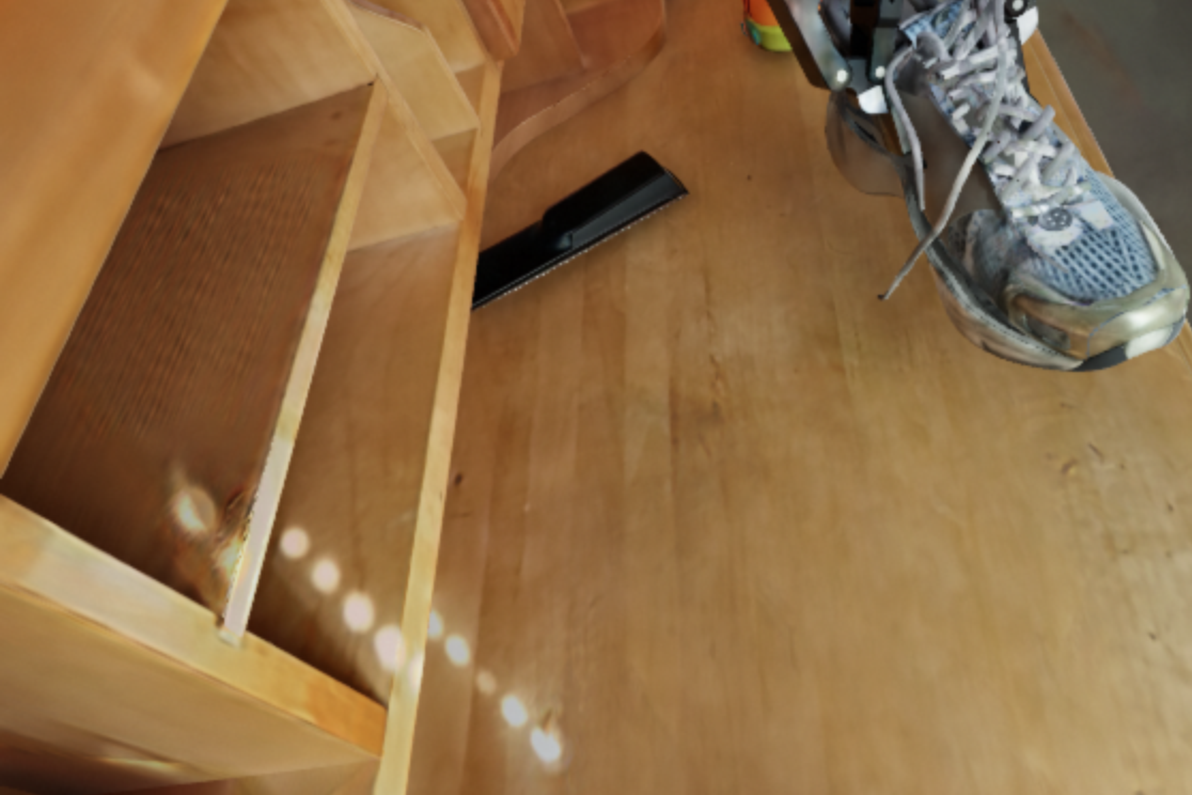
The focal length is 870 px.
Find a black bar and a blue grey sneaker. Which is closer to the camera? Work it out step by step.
Black bar: pixel (616, 206), depth ≈ 63.9 cm
Blue grey sneaker: pixel (1096, 293), depth ≈ 35.5 cm
Depths: 35.5 < 63.9
Answer: blue grey sneaker
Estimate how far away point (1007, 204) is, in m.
0.380
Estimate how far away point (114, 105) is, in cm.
15.7
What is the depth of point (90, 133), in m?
0.150
